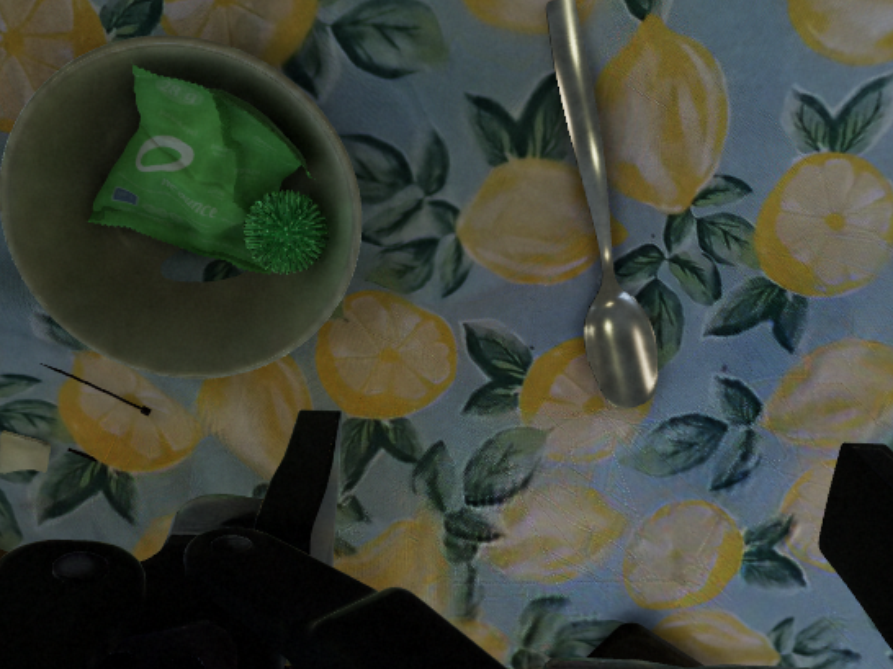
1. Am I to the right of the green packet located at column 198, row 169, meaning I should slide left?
Yep
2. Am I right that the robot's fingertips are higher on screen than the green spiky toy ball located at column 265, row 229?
Nope.
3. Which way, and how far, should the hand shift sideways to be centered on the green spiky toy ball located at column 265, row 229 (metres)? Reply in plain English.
The off-center distance of the green spiky toy ball located at column 265, row 229 from the gripper centerline is 0.101 m to the left.
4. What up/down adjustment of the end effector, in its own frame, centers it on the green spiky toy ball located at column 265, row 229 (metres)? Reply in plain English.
The up/down offset of the green spiky toy ball located at column 265, row 229 from the tool axis, in the gripper's frame, is 0.016 m down.
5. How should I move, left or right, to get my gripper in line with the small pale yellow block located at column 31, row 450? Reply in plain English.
Relative to my fingers, the small pale yellow block located at column 31, row 450 is on my left.
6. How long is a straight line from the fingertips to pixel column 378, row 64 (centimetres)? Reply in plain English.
The separation between the fingertips and pixel column 378, row 64 measures 30.0 cm.
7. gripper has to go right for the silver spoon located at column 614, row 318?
Yep
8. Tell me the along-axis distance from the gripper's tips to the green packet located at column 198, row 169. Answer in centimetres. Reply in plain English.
The approach-axis offset between the TCP and the green packet located at column 198, row 169 is 24.9 cm.
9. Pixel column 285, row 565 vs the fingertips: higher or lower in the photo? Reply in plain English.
Pixel column 285, row 565 is lower in the photo.
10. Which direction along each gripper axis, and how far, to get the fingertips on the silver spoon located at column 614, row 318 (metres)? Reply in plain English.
Using the gripper's own axes, the move from the fingertips to the silver spoon located at column 614, row 318 is 0.069 m to the right, 0.076 m down and 0.305 m forward.
